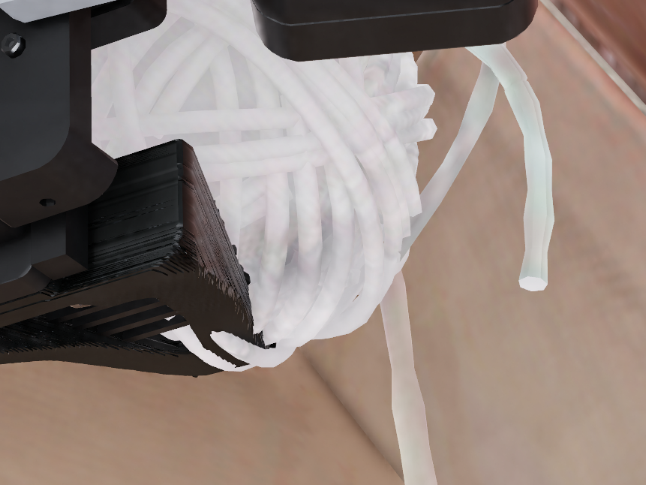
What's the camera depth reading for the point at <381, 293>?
23.9 inches
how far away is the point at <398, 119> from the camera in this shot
23.3 inches
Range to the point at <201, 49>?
22.7 inches
